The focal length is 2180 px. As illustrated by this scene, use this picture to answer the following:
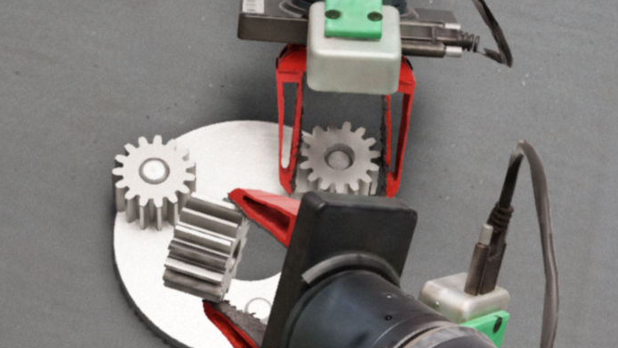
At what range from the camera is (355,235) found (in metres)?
0.861

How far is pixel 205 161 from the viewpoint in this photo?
3.693ft

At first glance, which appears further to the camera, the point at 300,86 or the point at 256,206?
the point at 300,86

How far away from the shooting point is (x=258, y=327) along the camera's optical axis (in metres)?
0.922

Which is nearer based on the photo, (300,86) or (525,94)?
(300,86)

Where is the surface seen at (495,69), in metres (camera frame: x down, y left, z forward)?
(-0.056, -0.100, 1.172)

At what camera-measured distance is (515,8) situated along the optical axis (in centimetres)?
119.3

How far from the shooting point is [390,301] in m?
0.834

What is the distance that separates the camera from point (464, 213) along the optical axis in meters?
1.128

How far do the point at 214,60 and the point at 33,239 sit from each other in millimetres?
142

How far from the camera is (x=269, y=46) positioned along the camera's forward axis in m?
1.172

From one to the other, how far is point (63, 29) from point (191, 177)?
134 millimetres

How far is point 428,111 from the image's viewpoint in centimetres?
115.7

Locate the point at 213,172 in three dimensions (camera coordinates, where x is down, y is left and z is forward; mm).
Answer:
(-1, 49, 1123)

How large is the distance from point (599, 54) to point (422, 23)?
0.630ft

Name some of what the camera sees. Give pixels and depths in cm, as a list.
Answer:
- silver gear (179, 183): 109.0 cm

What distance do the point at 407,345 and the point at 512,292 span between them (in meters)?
0.310
